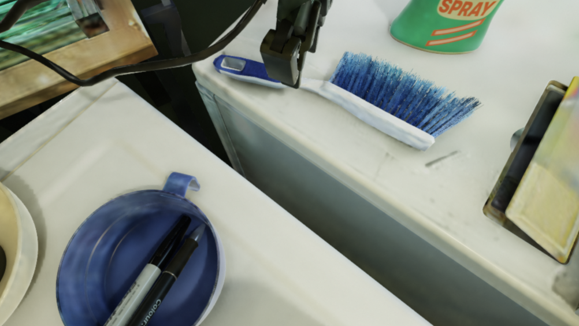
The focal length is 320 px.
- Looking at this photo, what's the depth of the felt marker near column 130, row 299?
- 20.3 cm.
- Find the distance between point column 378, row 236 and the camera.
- 48.7 cm.
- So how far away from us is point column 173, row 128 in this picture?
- 29.6 cm.
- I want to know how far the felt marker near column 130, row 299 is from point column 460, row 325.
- 62.9 cm.
